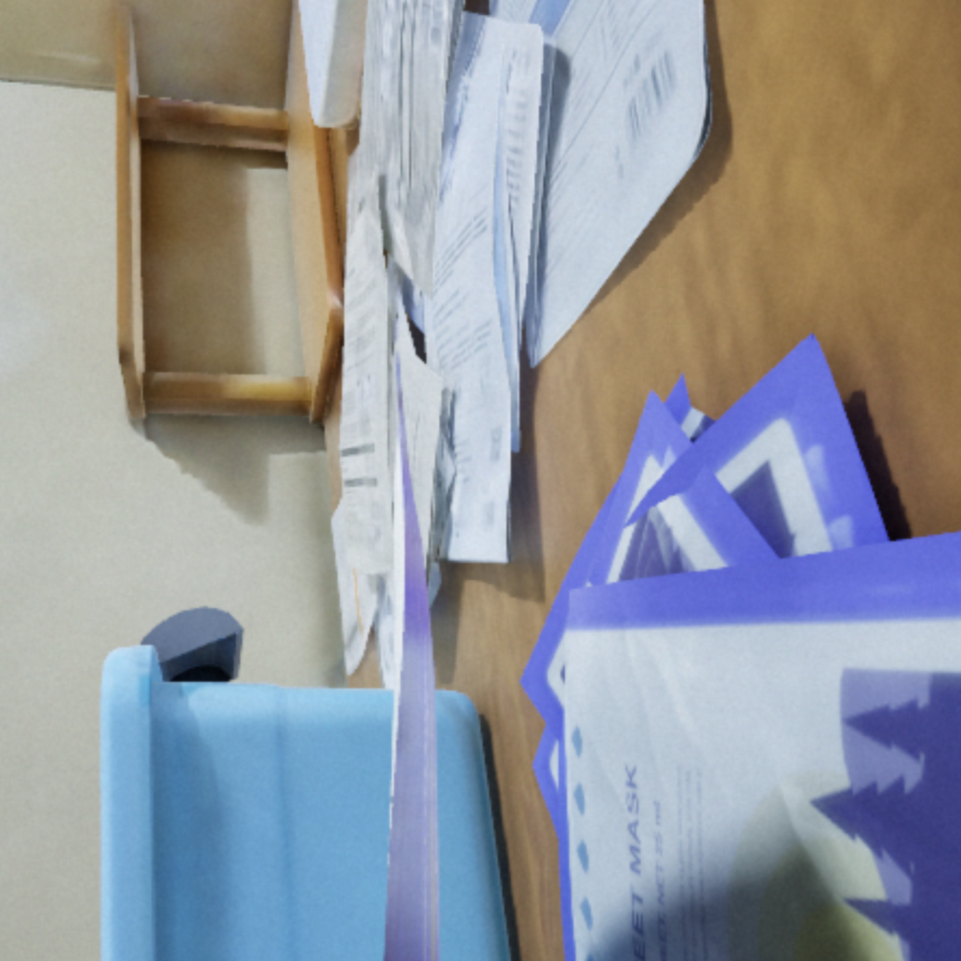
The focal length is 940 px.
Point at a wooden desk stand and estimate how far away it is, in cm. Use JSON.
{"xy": [182, 115], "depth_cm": 76.1}
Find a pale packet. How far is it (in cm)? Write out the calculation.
Pixel: (475, 425)
Edges: (462, 114), (471, 562)
Apparent span = √((471 - 462)² + (562 - 114)²) = 448 px
Physical span ≈ 15.1 cm
Distance = focal length · physical span / apparent span = 940 · 15.1 / 448 = 31.7 cm
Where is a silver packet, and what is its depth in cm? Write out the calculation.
Pixel: (362, 258)
Edges: (359, 201), (368, 573)
Apparent span = √((368 - 359)² + (573 - 201)²) = 372 px
Physical span ≈ 17.3 cm
Distance = focal length · physical span / apparent span = 940 · 17.3 / 372 = 43.7 cm
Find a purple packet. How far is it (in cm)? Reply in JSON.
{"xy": [708, 542], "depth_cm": 17.0}
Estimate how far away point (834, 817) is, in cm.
13.0
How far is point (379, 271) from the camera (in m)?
0.401
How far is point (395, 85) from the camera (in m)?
0.361
